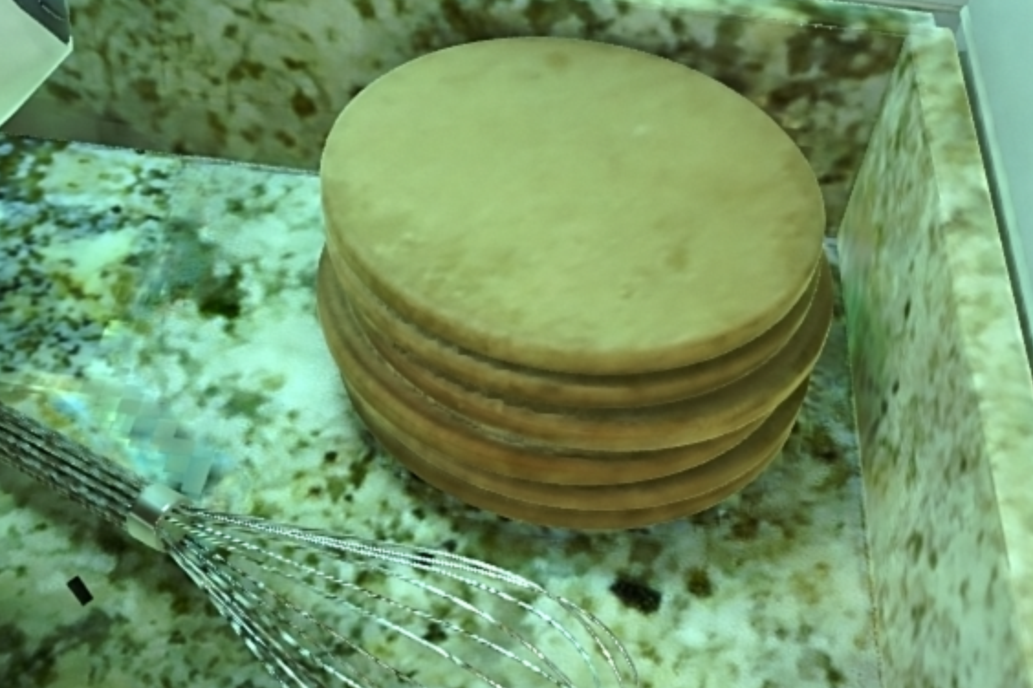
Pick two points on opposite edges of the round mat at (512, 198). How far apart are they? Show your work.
True size ≈ 17.3 cm
Opposite edges: (320, 174), (823, 237)
Size in pixels = √((823 − 320)² + (237 − 174)²) = 507 px
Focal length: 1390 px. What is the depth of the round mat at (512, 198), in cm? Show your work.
Distance from the camera = focal length × true size ÷ size in pixels = 1390 × 17.3 ÷ 507 = 47.4 cm
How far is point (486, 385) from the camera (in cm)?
44.4
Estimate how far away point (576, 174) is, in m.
0.486
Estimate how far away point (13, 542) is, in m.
0.471
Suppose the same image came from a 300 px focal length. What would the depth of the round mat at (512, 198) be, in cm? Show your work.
Distance from the camera = focal length × true size ÷ size in pixels = 300 × 17.3 ÷ 507 = 10.2 cm
